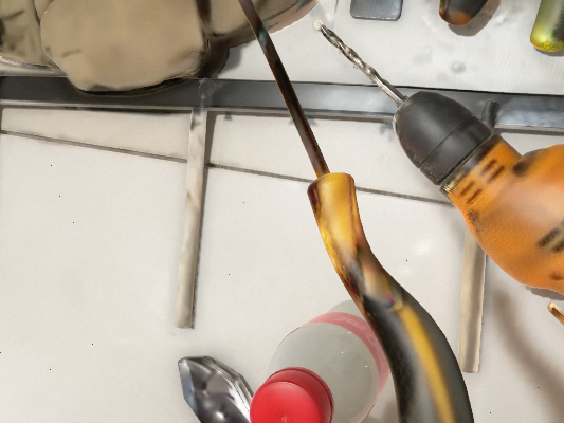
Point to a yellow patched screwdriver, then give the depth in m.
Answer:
(414, 336), 0.175 m

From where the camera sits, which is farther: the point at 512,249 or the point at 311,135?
the point at 512,249

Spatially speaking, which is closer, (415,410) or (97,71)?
(415,410)

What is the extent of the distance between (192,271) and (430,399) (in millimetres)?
293

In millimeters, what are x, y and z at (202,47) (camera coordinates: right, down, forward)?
(-49, -102, 417)

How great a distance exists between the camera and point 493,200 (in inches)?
13.37

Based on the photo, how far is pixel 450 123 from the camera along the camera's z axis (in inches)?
13.68

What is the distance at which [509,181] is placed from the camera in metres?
0.336

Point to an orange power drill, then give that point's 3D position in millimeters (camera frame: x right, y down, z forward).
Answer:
(558,198), at (133, -6, 324)

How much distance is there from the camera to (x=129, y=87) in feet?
1.411

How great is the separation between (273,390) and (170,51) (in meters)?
0.236

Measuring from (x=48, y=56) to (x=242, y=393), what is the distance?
0.260m

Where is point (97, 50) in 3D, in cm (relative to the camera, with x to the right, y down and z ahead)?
(-11.5, -10.0, 41.9)

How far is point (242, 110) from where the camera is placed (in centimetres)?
43.1

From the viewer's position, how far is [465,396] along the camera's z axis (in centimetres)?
17.3

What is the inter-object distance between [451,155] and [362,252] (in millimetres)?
175

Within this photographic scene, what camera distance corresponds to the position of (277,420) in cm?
25.5

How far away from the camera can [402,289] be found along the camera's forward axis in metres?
0.185

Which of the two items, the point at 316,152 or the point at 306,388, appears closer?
the point at 316,152
